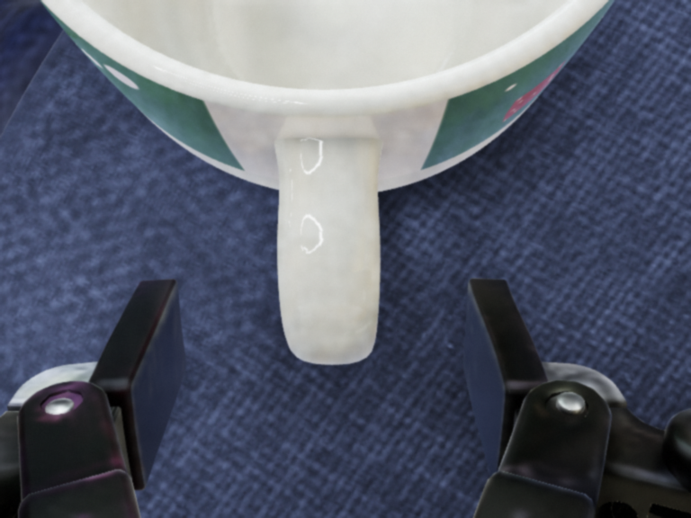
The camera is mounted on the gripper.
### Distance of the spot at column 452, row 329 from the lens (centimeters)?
19.4 cm

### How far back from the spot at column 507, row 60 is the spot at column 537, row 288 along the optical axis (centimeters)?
8.4 cm

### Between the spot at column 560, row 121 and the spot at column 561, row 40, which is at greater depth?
the spot at column 560, row 121

